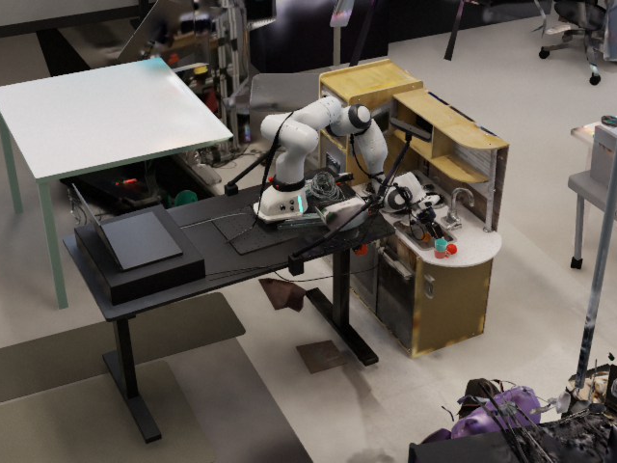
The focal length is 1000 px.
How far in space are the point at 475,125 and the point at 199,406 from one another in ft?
5.428

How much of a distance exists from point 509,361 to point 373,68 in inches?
58.16

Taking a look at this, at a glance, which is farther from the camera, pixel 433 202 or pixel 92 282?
pixel 433 202

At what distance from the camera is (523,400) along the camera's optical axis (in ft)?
10.840

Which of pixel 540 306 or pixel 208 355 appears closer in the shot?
pixel 208 355

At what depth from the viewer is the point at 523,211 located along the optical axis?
5.482 m

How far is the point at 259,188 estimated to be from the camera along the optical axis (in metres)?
4.320

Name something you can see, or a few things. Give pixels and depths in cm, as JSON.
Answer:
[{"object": "laptop", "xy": [149, 244], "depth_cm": 378.2}, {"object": "coiled grey cable", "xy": [329, 179], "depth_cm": 425.4}, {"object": "door", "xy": [395, 280], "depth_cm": 439.2}]

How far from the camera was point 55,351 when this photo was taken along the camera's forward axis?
4468mm

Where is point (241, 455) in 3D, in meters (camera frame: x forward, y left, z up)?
(3.943, 0.265, -0.888)

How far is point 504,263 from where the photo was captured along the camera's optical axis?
5063mm

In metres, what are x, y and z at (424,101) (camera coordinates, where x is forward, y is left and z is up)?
(4.390, -0.511, 0.571)

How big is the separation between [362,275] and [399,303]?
321 mm

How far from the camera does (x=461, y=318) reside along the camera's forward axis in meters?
4.464

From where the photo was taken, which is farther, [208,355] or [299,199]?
[208,355]

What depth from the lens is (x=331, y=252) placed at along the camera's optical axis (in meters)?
3.920

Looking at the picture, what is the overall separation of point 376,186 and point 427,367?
2.742ft

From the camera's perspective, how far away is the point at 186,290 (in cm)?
370.9
